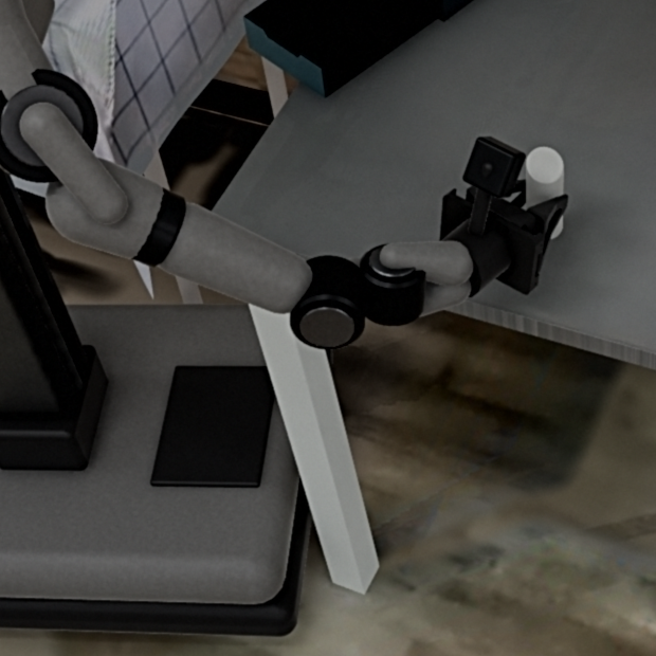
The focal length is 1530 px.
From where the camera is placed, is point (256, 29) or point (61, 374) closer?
point (256, 29)

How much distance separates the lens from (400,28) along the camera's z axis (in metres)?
1.653

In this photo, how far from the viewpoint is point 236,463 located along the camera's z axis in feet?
6.652

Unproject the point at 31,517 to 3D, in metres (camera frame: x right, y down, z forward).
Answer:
(-0.393, 0.252, 2.027)

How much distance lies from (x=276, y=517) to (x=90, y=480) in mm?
263

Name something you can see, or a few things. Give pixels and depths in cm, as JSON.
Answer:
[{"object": "small white cylinder", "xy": [542, 188], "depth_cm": 138.2}]

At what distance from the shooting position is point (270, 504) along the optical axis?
6.542ft

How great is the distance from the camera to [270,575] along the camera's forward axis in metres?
1.945

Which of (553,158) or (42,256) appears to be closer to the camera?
(553,158)

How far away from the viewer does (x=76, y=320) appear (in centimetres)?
223.9

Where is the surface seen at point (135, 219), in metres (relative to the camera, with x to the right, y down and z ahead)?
(-0.153, -0.086, 1.216)

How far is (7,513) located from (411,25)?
85.9 centimetres

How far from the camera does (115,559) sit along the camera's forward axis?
1.971m

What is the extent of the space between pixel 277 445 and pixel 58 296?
0.354 m

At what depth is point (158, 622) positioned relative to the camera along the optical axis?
202.2cm

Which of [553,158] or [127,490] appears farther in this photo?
[127,490]

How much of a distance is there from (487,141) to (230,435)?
86.5 cm

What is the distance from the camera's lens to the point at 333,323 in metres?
1.280
